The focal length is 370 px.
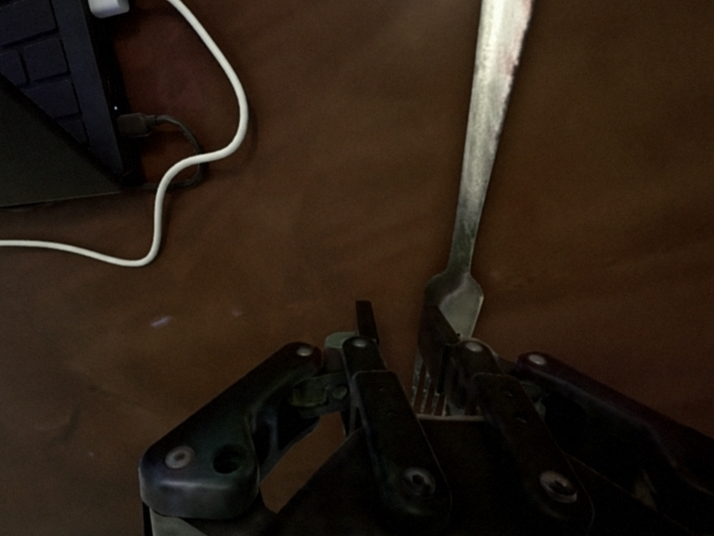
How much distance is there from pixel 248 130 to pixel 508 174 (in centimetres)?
12.0

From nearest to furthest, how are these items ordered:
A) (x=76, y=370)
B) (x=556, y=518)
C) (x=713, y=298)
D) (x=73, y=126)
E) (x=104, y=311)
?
(x=556, y=518) < (x=713, y=298) < (x=73, y=126) < (x=104, y=311) < (x=76, y=370)

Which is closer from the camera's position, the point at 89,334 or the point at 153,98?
the point at 153,98

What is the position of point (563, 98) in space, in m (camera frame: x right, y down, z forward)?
(0.077, -0.063, 0.143)

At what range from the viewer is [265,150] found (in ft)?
0.583

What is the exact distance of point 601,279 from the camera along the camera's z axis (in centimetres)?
15.7

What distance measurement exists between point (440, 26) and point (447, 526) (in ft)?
0.528

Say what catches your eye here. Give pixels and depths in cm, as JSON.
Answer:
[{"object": "charging plug", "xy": [139, 123], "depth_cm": 17.6}, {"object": "white cable", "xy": [174, 170], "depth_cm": 18.1}, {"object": "metal utensil", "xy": [508, 13], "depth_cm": 13.6}]

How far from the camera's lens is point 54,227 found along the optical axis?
0.227 m

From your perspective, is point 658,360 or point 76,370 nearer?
point 658,360

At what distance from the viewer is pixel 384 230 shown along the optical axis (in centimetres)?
17.4

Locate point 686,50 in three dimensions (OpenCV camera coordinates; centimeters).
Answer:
(11.0, -7.3, 13.1)

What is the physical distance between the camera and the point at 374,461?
0.074m

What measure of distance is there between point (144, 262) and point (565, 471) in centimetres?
21.9

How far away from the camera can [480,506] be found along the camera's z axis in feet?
0.229

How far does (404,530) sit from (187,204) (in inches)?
7.28

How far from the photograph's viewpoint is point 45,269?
24.0 cm

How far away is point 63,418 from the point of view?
281 millimetres
